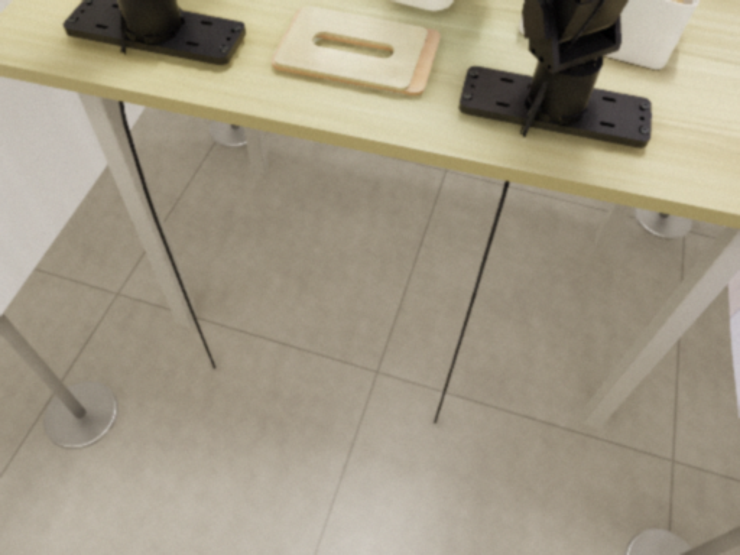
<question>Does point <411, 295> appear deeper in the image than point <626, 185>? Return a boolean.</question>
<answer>True</answer>
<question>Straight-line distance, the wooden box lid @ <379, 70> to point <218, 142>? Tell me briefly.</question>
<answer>Estimated: 3.5 ft.</answer>
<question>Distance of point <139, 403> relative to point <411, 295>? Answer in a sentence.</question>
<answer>That's roughly 2.0 ft.</answer>
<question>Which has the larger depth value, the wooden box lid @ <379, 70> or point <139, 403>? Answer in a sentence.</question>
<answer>Point <139, 403>, it's more distant.</answer>
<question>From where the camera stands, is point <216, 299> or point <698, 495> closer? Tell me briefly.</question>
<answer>Closer: point <698, 495></answer>
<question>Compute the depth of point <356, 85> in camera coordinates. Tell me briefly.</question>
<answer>Roughly 2.4 ft.</answer>
